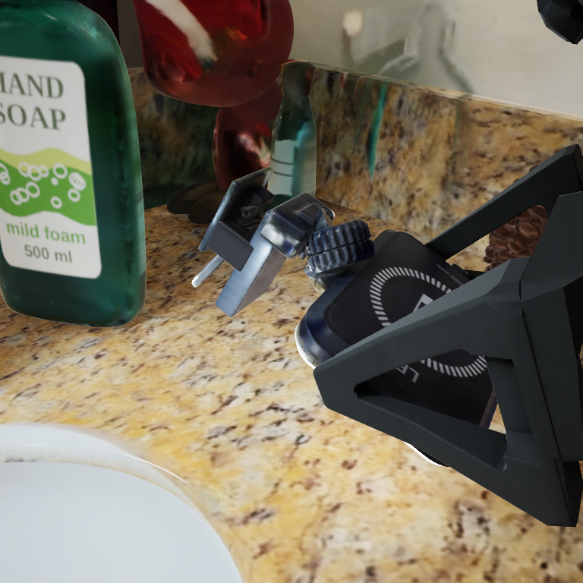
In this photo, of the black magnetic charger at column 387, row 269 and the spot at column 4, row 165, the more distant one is the spot at column 4, row 165.
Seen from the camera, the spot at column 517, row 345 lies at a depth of 15 cm.
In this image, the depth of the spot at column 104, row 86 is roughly 28 cm.
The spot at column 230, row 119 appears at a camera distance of 46 cm.
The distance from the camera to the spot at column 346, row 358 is 19 cm.
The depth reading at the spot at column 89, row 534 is 28 cm.
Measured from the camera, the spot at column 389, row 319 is 22 cm away.
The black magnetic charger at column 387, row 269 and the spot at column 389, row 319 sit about 3 cm from each other.
